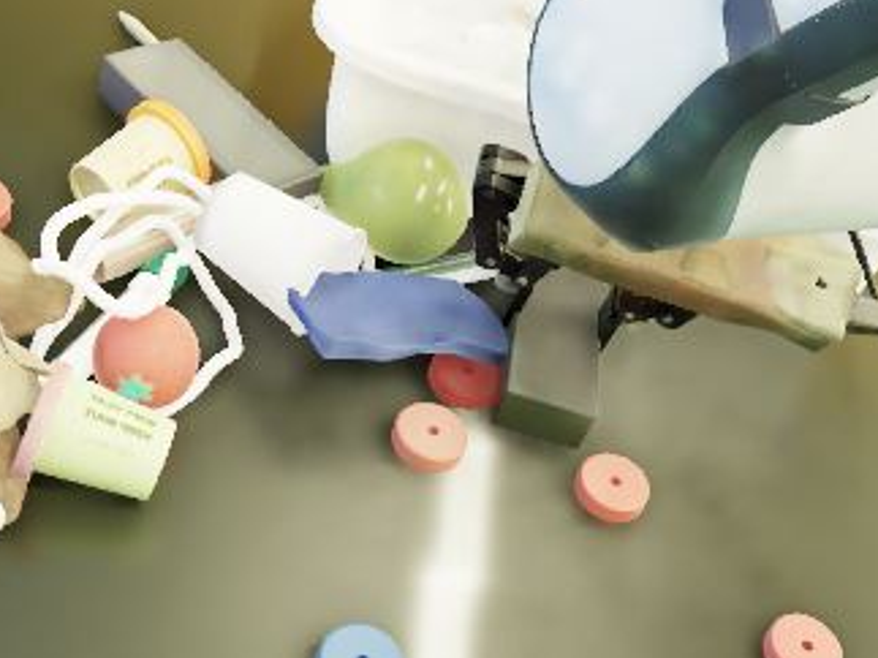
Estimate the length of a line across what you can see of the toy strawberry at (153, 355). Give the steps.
Real size ≈ 4.5 cm
Endpoints: (99, 329), (195, 376)
Size in pixels = √((195 - 99)² + (376 - 329)²) = 107 px
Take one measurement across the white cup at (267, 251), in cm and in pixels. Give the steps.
Real size ≈ 4.9 cm
Endpoints: (241, 285), (305, 204)
Size in pixels = √((305 - 241)² + (285 - 204)²) = 103 px
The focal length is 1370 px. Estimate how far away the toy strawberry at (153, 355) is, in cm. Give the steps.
Distance from the camera = focal length · real size / size in pixels = 1370 · 4.5 / 107 = 57.6 cm
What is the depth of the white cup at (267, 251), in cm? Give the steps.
Distance from the camera = focal length · real size / size in pixels = 1370 · 4.9 / 103 = 65.2 cm
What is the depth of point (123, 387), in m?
0.592
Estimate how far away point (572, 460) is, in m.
0.685
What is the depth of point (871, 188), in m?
0.411
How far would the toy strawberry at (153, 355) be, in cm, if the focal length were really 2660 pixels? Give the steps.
Distance from the camera = focal length · real size / size in pixels = 2660 · 4.5 / 107 = 111.9 cm
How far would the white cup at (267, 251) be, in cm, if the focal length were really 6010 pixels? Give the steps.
Distance from the camera = focal length · real size / size in pixels = 6010 · 4.9 / 103 = 285.9 cm
